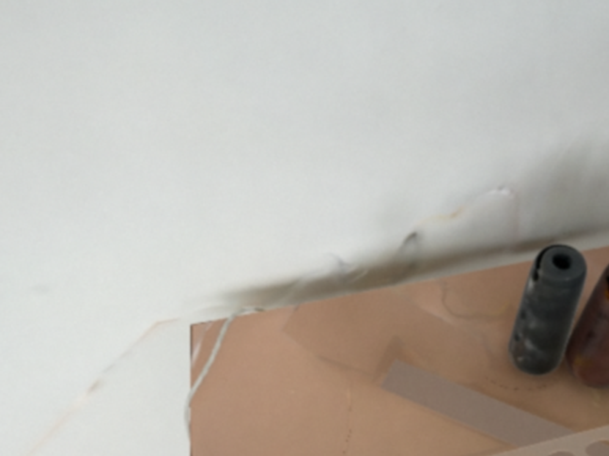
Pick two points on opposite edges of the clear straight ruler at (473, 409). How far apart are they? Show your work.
Physical size: about 12.6 cm
Opposite edges: (387, 374), (548, 440)
Apparent size = sqrt((548 - 387)^2 + (440 - 374)^2) = 174 px
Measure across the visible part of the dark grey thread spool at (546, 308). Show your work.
Physical size: about 3.5 cm
Opposite edges: (521, 301), (574, 317)
Apparent size = sqrt((574 - 521)^2 + (317 - 301)^2) = 55 px
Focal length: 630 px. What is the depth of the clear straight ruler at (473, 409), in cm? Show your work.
Depth = focal length * physical size / apparent size = 630 * 12.6 / 174 = 45.6 cm
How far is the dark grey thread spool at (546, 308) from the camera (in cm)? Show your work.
Depth = focal length * physical size / apparent size = 630 * 3.5 / 55 = 40.1 cm
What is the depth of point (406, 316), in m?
0.514
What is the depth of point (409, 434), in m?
0.453
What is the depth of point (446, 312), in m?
0.513
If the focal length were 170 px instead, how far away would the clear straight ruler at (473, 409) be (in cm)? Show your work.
Depth = focal length * physical size / apparent size = 170 * 12.6 / 174 = 12.3 cm
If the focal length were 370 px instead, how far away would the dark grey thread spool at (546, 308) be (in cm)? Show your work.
Depth = focal length * physical size / apparent size = 370 * 3.5 / 55 = 23.5 cm
